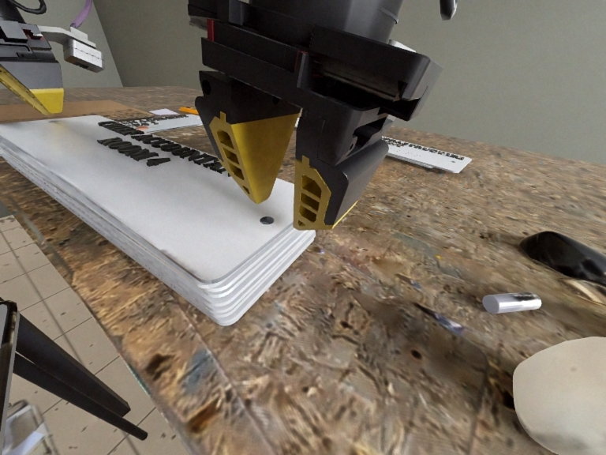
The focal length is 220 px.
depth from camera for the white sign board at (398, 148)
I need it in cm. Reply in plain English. It's about 50.2cm away.
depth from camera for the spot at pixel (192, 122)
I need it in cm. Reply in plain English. It's roughly 61.3cm from the lens.
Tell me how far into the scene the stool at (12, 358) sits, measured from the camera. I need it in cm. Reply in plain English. 34.9cm or so.
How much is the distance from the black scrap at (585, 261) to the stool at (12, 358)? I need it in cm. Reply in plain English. Roughly 76.7cm in a straight line.
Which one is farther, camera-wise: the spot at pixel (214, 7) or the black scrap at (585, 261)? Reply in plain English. The black scrap at (585, 261), by depth.
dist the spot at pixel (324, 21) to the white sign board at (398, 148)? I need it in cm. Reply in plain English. Somewhere around 49.6cm.
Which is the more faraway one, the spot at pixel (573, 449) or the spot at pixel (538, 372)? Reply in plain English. The spot at pixel (538, 372) sits farther back.
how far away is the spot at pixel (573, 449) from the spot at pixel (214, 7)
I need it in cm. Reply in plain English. 24.3cm
